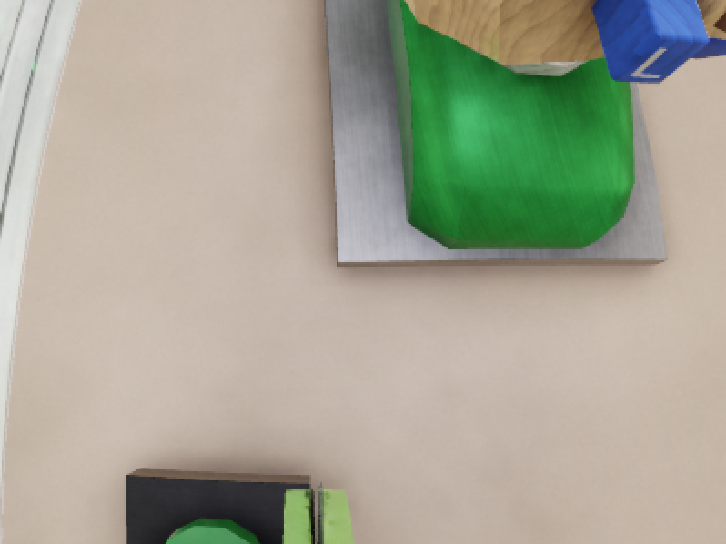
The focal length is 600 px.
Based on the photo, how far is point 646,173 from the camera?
27.5 centimetres

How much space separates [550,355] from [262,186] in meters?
0.15

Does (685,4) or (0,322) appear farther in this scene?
(0,322)

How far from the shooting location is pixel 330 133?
0.919 ft

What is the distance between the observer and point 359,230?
257mm

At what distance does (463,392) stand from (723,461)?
0.15m

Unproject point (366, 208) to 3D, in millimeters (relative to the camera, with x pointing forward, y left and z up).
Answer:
(260, -2, 27)

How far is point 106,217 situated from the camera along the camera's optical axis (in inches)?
10.40

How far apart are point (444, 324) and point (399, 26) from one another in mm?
132

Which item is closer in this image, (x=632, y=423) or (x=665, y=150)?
(x=632, y=423)

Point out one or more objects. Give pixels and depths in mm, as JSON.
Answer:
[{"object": "blue earbud", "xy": [655, 24], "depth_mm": 106}]

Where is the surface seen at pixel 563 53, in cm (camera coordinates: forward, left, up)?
(15.5, -5.7, 6.0)

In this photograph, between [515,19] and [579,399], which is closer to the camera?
[515,19]

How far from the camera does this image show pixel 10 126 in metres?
0.42

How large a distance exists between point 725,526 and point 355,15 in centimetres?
32.3

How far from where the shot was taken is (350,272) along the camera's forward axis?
26.9 centimetres

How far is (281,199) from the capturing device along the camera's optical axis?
0.27 meters

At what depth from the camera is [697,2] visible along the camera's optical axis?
11.0cm
